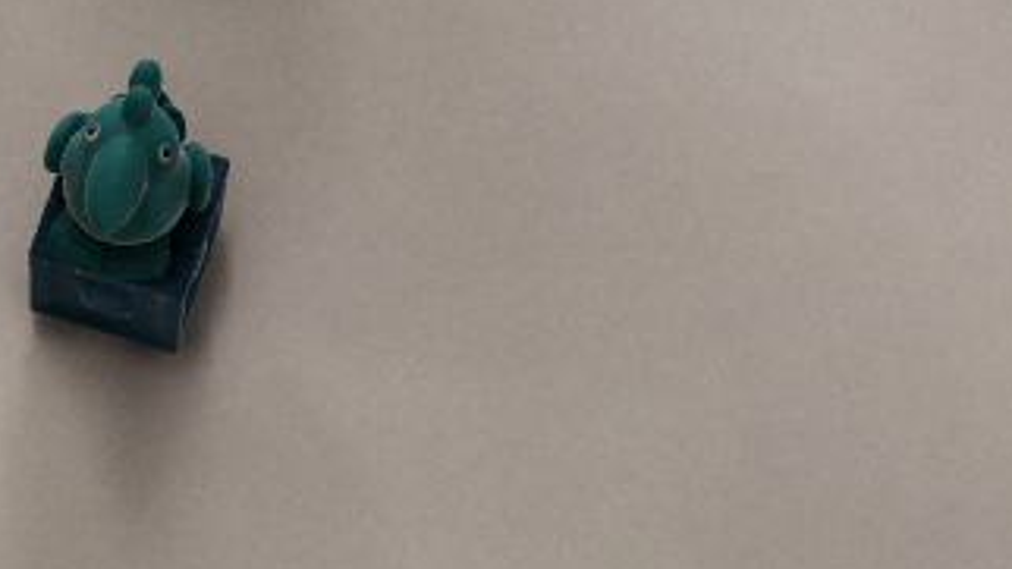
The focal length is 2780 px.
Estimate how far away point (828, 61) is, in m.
1.023
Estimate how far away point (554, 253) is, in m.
0.986
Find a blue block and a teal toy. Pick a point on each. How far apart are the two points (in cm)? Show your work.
Blue block: pixel (114, 300), depth ≈ 93.6 cm
Teal toy: pixel (146, 152), depth ≈ 87.5 cm
Offset across the image ≈ 5.1 cm
Depth offset = 93.6 − 87.5 = 6.1 cm
Distance = √(offset across the image² + depth offset²) = √(5.1² + 6.1²) = 8.0 cm
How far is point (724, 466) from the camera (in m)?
0.954
